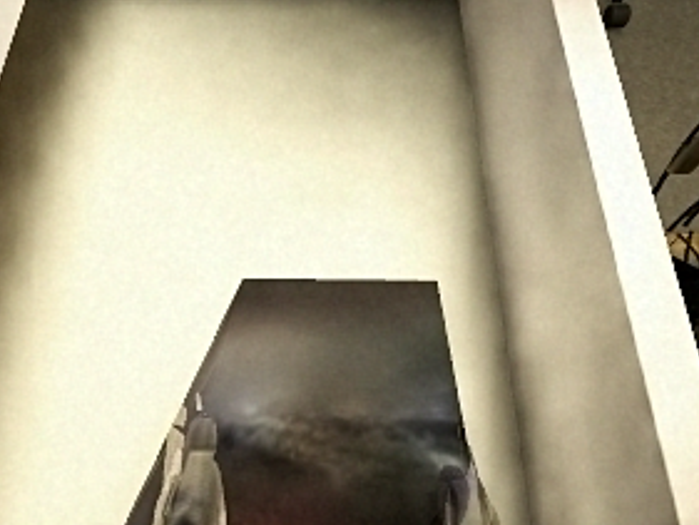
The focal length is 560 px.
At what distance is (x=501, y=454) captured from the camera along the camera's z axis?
0.244 m

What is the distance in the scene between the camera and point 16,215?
0.955 feet

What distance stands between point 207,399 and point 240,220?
0.564 feet

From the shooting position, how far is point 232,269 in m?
0.282

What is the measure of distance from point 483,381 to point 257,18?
26.9cm

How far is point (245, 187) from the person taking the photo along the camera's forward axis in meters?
0.306

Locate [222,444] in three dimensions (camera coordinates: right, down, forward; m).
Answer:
(-0.029, 0.042, 0.123)

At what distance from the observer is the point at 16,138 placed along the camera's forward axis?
0.315 metres

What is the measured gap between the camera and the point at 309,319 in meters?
0.158

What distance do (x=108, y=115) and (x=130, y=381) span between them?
164mm

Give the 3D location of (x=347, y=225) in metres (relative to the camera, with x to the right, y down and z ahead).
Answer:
(-0.002, -0.019, 0.297)

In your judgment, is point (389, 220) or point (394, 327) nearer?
point (394, 327)

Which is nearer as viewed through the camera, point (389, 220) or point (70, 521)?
point (70, 521)

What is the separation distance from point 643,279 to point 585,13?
0.116 metres

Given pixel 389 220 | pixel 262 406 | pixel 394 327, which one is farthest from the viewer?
pixel 389 220

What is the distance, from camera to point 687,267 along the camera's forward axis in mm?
975

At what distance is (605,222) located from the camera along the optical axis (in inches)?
7.10

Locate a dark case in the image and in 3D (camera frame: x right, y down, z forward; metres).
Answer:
(312, 369), at (-0.010, 0.028, 0.142)
